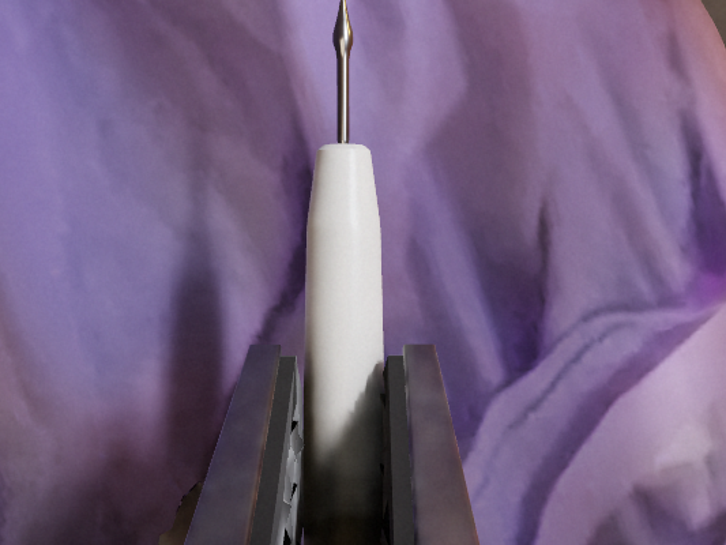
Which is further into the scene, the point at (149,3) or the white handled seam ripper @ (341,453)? point at (149,3)
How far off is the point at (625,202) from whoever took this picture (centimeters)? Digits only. 17
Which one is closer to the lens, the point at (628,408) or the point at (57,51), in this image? point at (57,51)
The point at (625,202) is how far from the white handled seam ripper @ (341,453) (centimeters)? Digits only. 9
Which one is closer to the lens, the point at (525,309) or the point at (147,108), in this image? point at (147,108)
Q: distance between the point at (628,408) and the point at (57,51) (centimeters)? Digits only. 13
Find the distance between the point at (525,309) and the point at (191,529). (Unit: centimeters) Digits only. 10
